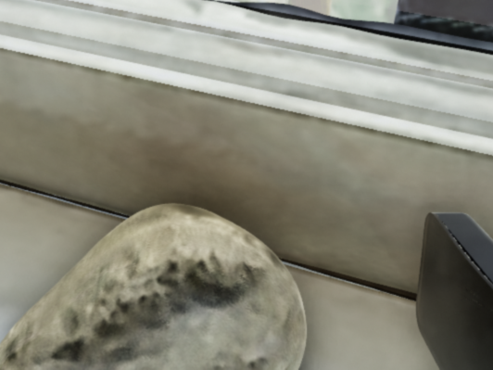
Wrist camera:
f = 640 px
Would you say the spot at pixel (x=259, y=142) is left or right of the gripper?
Right
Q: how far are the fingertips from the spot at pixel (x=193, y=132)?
About 2.6 centimeters
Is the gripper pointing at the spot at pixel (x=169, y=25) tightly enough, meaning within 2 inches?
Yep
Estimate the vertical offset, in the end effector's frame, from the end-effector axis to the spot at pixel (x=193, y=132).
Up by 1.5 centimeters
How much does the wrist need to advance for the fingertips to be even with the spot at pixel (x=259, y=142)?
About 1.6 centimeters
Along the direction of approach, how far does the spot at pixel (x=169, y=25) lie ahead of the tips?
About 2.8 centimeters
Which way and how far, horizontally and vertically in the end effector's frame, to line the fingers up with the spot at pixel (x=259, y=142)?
Right by 1.3 centimeters, up by 1.5 centimeters
